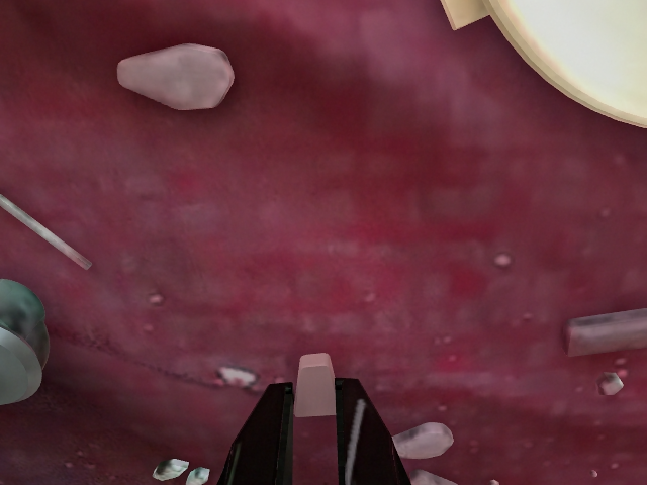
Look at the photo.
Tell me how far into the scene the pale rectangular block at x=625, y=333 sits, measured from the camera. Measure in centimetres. 10.8
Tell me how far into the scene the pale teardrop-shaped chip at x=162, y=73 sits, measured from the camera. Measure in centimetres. 8.3
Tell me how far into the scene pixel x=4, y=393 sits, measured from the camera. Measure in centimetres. 9.9
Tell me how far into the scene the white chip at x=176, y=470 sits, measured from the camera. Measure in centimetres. 13.2
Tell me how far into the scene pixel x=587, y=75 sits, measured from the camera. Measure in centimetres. 8.0
